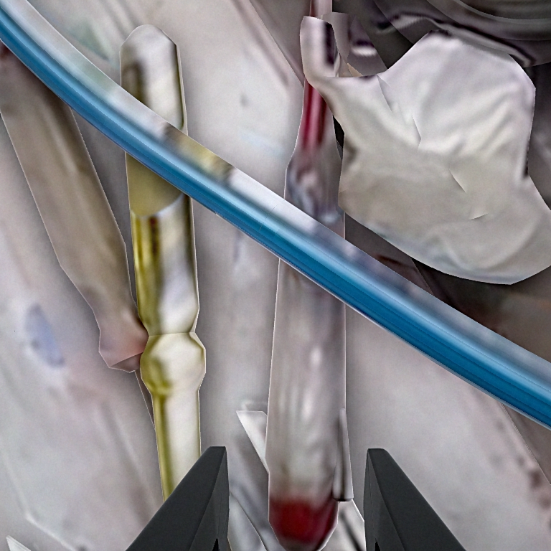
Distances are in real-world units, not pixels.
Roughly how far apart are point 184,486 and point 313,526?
4.2 cm

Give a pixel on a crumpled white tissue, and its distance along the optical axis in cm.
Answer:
(420, 173), 12.4 cm

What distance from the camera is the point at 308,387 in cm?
12.3

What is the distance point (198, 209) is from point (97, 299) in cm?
3.2

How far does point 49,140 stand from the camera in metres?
0.134

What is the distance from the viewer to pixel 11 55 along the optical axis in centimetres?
13.7

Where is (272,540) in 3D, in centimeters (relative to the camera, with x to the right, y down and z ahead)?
(-0.1, 6.1, 14.0)

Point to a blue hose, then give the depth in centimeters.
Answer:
[201,167], 12.3 centimeters

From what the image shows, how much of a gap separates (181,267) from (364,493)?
2.34 inches

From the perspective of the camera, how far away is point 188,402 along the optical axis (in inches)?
5.17

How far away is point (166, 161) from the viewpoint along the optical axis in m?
0.124

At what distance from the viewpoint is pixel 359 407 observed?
0.470 feet

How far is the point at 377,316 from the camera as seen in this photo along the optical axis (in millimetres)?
113

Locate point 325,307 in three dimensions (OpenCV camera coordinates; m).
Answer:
(0.010, 0.007, 0.127)

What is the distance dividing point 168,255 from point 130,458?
0.049 meters

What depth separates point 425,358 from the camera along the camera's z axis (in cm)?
14.4
